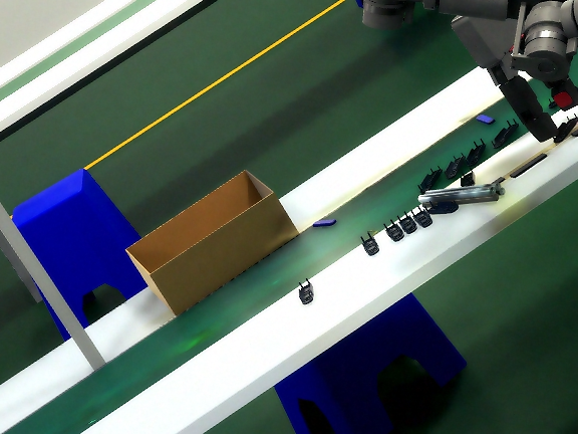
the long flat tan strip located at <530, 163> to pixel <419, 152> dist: 48 centimeters.
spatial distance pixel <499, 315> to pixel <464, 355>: 16 centimeters.
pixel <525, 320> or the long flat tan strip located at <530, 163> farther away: Pixel <525, 320>.
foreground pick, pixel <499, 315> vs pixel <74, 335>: Pixel <74, 335>.
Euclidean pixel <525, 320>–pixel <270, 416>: 77 centimeters.
